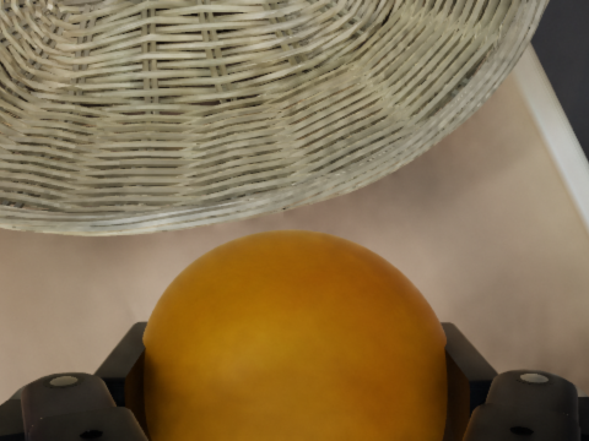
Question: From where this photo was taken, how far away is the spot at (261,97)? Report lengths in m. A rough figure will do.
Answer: That's 0.25 m.

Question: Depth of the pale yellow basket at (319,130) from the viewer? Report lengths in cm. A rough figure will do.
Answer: Roughly 23 cm.

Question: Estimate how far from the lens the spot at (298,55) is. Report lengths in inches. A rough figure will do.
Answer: That's 10 in.

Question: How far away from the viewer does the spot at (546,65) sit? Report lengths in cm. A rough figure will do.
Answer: About 126 cm from the camera.

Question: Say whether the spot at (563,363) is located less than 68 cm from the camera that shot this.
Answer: yes

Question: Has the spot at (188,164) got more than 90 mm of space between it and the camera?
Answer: yes

